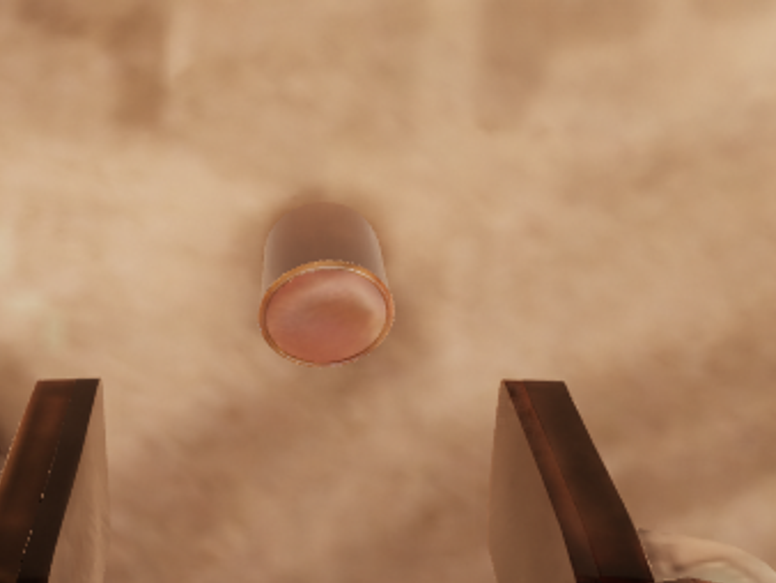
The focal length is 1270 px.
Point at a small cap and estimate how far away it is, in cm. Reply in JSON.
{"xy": [340, 267], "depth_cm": 18.5}
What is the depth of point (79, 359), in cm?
21.8
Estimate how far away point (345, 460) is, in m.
0.225
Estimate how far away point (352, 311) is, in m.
0.191
